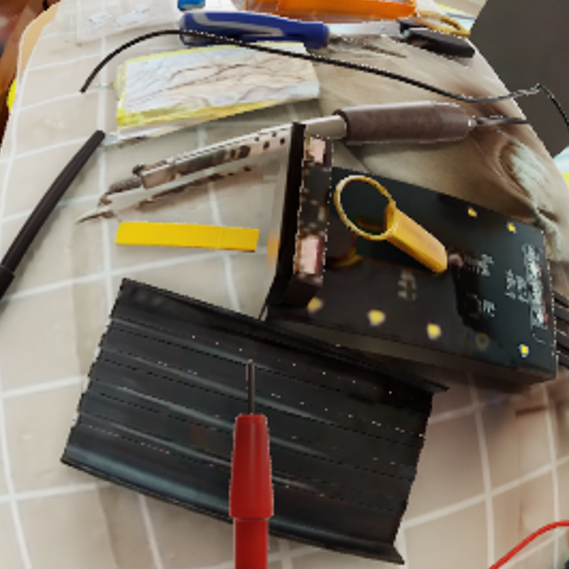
Which is nearer in depth, the soldering iron at (450, 122) or the spot at pixel (112, 413)?
=> the spot at pixel (112, 413)
From where this photo was taken, how far away is the orange tool case at (270, 3) (centimeters)? No need to be exact.
=> 20 cm
What's the depth to the red test probe at (249, 448) (centimeters)? No need to be exact.
=> 8 cm
